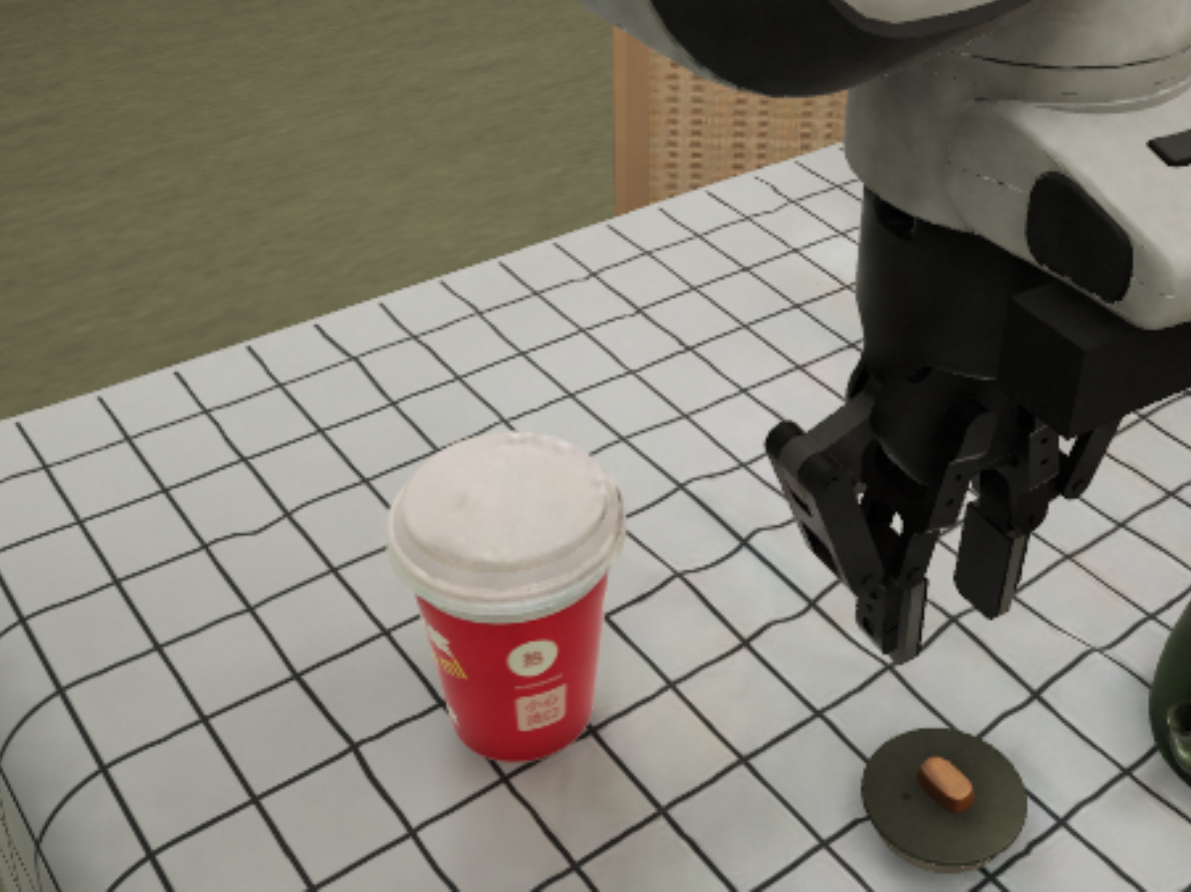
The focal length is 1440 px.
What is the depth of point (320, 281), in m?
2.17
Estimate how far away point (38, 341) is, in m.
2.01
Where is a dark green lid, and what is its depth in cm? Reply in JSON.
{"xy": [928, 819], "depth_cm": 51.6}
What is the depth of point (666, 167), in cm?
135.0
